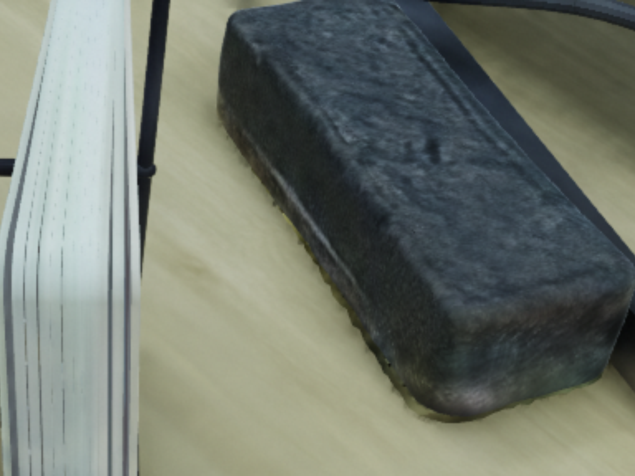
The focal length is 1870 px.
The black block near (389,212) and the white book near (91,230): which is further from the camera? The black block.
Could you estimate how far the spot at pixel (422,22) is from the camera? 50 cm.
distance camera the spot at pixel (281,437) 40 cm.
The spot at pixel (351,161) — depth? 43 cm.
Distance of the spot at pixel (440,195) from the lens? 42 cm.
